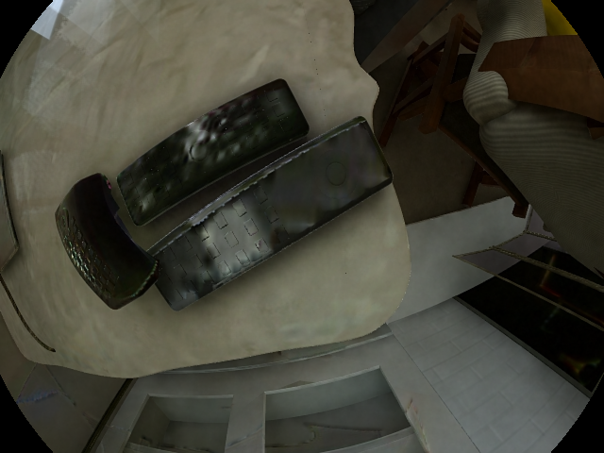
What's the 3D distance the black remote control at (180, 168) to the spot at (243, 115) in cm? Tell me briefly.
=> I get 5.1 centimetres.
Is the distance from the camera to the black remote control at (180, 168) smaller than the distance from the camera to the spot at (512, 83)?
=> Yes
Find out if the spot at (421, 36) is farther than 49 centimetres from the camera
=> Yes
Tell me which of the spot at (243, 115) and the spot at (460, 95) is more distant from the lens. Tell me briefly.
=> The spot at (460, 95) is farther.
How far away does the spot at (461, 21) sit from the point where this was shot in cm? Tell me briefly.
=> It's 37.0 centimetres away.
